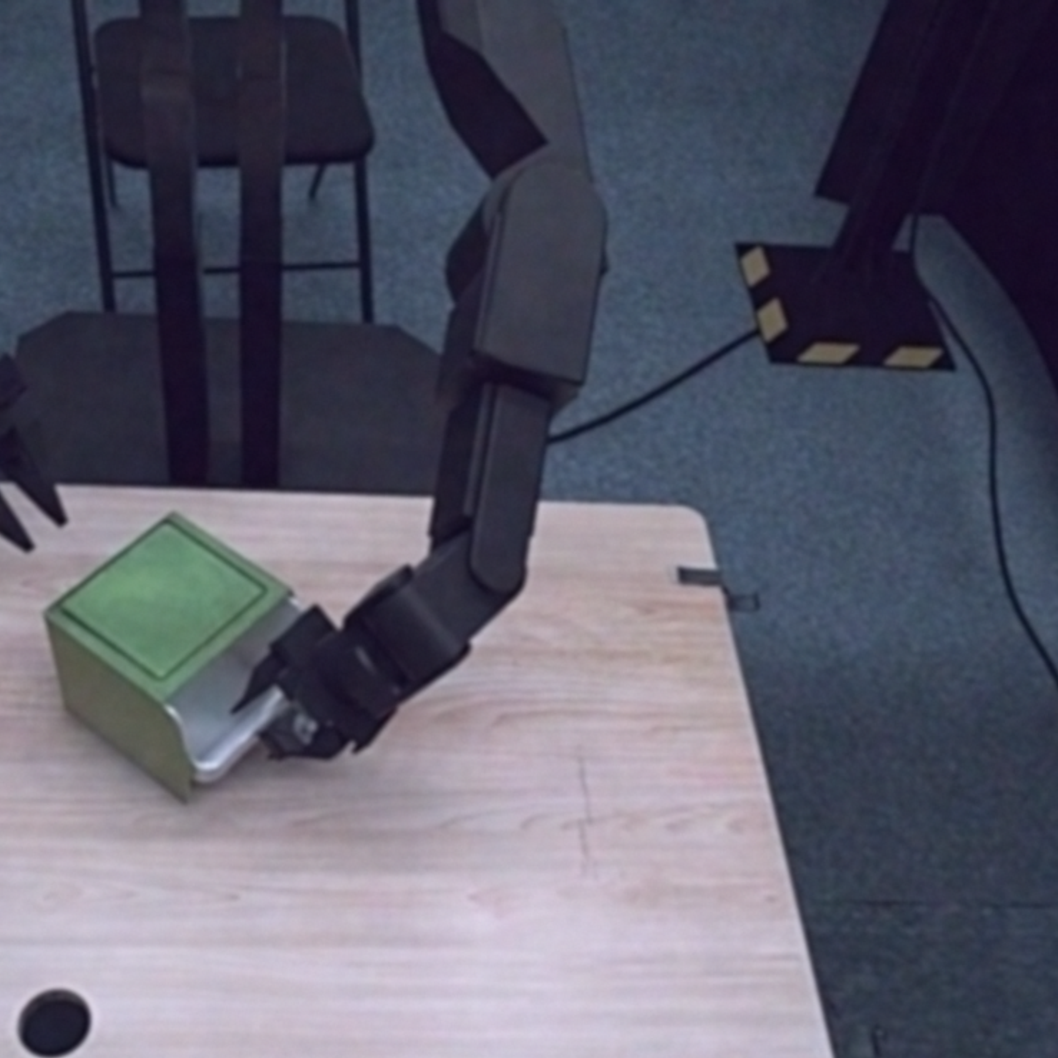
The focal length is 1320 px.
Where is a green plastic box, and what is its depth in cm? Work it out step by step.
Position in the image: (176, 593)
Opposite edges: (96, 735), (223, 543)
Apparent size = √((223 - 96)² + (735 - 543)²) = 230 px
Physical size ≈ 18.2 cm
Distance from the camera = focal length × physical size / apparent size = 1320 × 18.2 / 230 = 104.5 cm
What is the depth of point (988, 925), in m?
1.718
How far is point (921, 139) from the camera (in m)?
2.328
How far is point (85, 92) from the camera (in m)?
2.016
